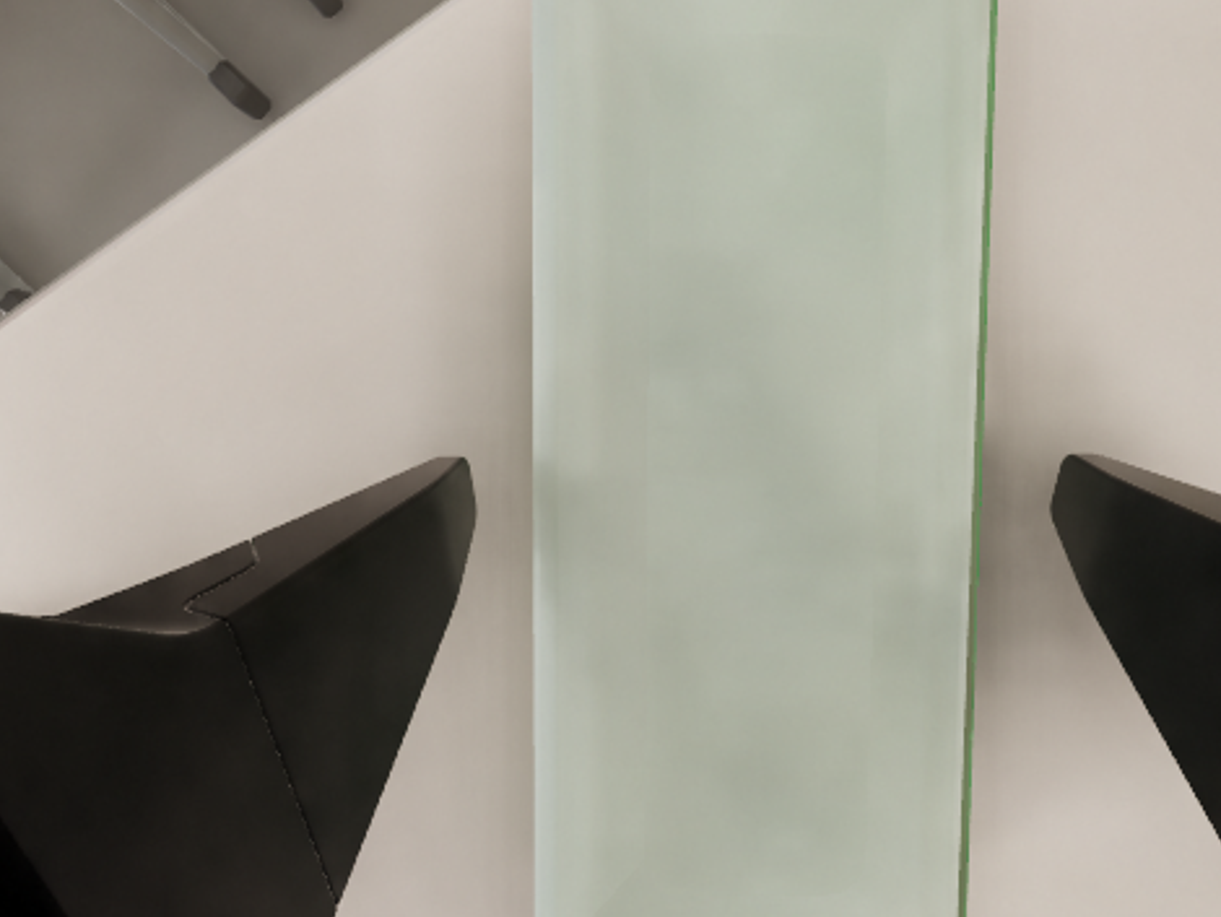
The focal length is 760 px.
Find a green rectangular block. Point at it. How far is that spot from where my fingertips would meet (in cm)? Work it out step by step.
Where the fingertips would meet: at (765, 489), depth: about 11.3 cm
Green rectangular block: at (720, 793), depth: about 10.6 cm
Ahead = object depth - fingertip depth = 10.6 - 11.3 = -0.7 cm
Right of the fingertips: about -0.7 cm
Down from the fingertips: about 4.3 cm
Distance = sqrt(ahead^2 + right^2 + down^2) = sqrt((-0.7)^2 + (-0.7)^2 + 4.3^2) = 4.4 cm
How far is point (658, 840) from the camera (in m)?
0.11
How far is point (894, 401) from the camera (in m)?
0.10
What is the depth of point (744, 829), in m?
0.11
